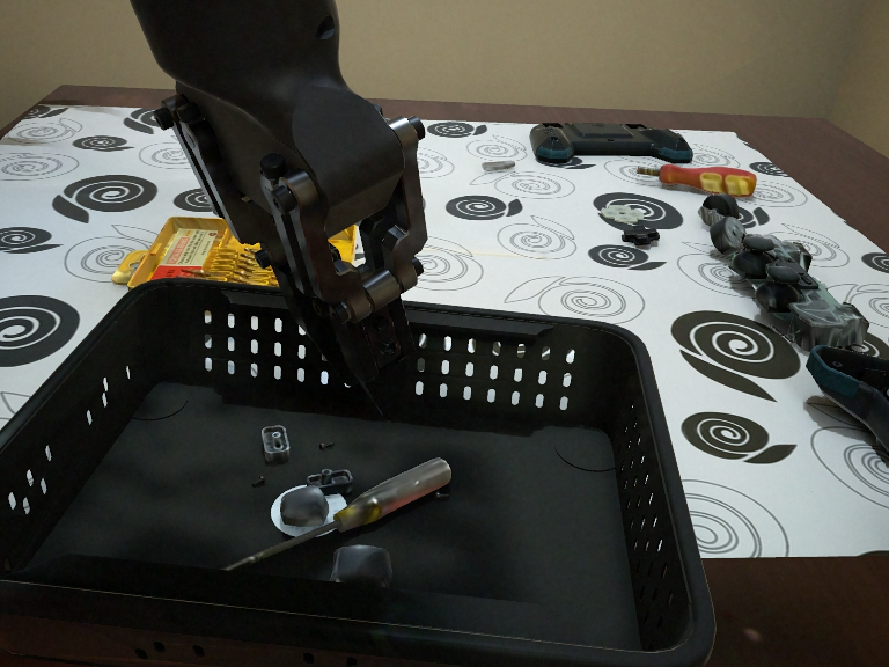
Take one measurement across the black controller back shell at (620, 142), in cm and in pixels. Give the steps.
Real size: about 15.0 cm
Edges: (530, 142), (688, 143)
Size in pixels = sqrt((688 - 530)^2 + (143 - 142)^2) = 158 px
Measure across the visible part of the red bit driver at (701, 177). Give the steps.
Real size: about 9.9 cm
Edges: (637, 168), (755, 185)
Size in pixels = sqrt((755 - 637)^2 + (185 - 168)^2) = 119 px
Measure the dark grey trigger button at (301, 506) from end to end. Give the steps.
Real size: about 1.9 cm
Edges: (280, 506), (328, 506)
Size in pixels = 328 - 280 = 48 px
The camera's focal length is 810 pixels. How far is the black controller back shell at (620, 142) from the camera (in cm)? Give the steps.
Distance = focal length * real size / size in pixels = 810 * 15.0 / 158 = 76.9 cm
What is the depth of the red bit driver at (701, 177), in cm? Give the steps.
Distance = focal length * real size / size in pixels = 810 * 9.9 / 119 = 67.4 cm
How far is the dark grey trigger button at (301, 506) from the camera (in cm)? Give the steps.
Distance = focal length * real size / size in pixels = 810 * 1.9 / 48 = 32.1 cm
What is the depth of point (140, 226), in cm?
57.3
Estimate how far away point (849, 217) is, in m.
0.677
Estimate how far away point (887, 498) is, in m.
0.370
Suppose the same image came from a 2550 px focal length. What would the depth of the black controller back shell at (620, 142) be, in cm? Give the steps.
Distance = focal length * real size / size in pixels = 2550 * 15.0 / 158 = 242.1 cm
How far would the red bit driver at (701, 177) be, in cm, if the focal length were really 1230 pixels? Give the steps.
Distance = focal length * real size / size in pixels = 1230 * 9.9 / 119 = 102.3 cm
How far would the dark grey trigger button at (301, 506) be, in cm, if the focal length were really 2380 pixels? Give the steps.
Distance = focal length * real size / size in pixels = 2380 * 1.9 / 48 = 94.2 cm
